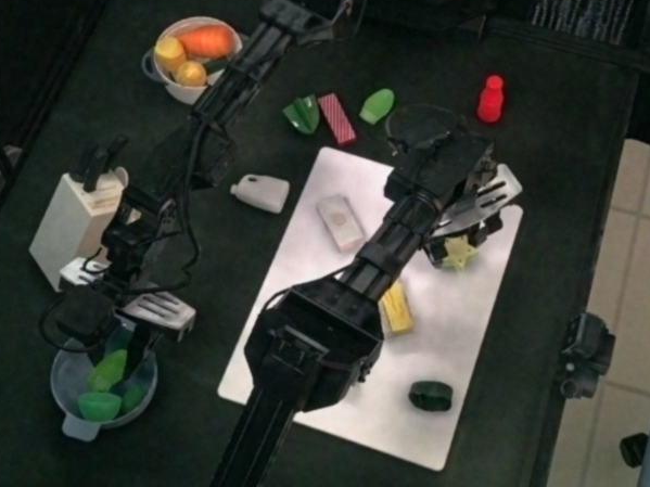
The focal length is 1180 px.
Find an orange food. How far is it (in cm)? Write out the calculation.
Location: (195, 41)
Edge pixels: (202, 26), (202, 58)
Size in the image = 58 - 26 = 32 px
True size ~ 4.2 cm
Depth = focal length * true size / size in the image = 1180 * 4.2 / 32 = 154.9 cm
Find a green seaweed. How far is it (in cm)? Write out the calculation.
Location: (428, 398)
Edge pixels: (409, 392), (451, 399)
Size in the image = sqrt((451 - 409)**2 + (399 - 392)**2) = 43 px
True size ~ 5.1 cm
Depth = focal length * true size / size in the image = 1180 * 5.1 / 43 = 140.0 cm
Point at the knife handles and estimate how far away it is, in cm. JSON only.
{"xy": [98, 163], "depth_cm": 133.8}
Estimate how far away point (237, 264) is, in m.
1.462
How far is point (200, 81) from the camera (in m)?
1.527
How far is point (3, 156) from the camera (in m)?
1.465
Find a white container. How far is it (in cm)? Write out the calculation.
Location: (273, 201)
Edge pixels: (237, 184), (285, 198)
Size in the image = sqrt((285 - 237)**2 + (198 - 184)**2) = 50 px
True size ~ 6.3 cm
Depth = focal length * true size / size in the image = 1180 * 6.3 / 50 = 148.7 cm
